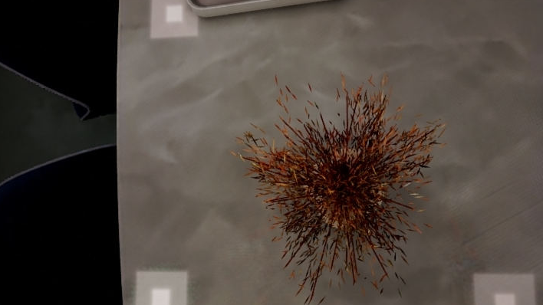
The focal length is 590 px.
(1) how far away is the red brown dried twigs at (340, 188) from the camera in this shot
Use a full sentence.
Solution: The camera is separated from the red brown dried twigs at (340, 188) by 79.9 centimetres.
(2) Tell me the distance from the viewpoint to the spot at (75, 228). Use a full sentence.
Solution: The distance from the camera to the spot at (75, 228) comes out to 101.7 centimetres.
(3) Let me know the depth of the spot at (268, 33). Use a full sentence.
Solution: In this image, the depth of the spot at (268, 33) is roughly 93.9 centimetres.
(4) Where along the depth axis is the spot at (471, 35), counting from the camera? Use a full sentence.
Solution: From the viewpoint of this photo, the spot at (471, 35) is 88.6 centimetres away.
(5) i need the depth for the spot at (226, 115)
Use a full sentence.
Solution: From the viewpoint of this photo, the spot at (226, 115) is 92.8 centimetres away.
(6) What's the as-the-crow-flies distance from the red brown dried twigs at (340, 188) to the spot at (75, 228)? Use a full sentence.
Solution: The spot at (75, 228) lies at a distance from the red brown dried twigs at (340, 188) of about 48.9 centimetres.
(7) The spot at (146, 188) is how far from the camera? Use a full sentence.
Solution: The camera sees the spot at (146, 188) at a depth of 93.0 centimetres.
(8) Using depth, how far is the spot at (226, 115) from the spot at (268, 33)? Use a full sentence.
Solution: A string stretched from the spot at (226, 115) to the spot at (268, 33) would measure 14.7 centimetres.
